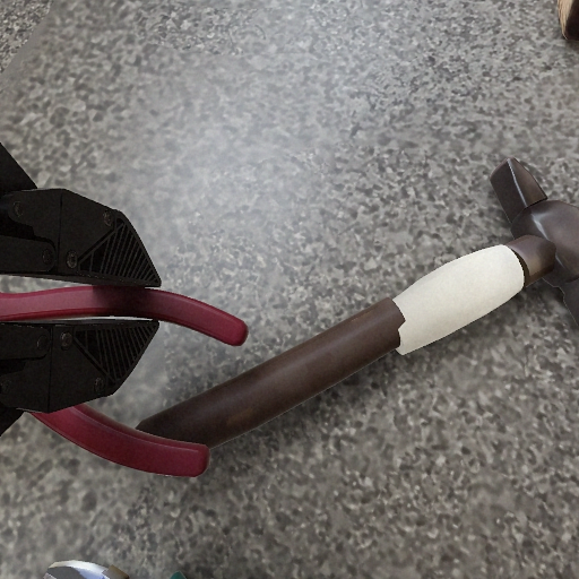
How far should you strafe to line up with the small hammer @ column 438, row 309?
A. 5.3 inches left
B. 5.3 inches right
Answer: B.
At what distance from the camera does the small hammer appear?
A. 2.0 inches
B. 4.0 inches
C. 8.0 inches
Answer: C.
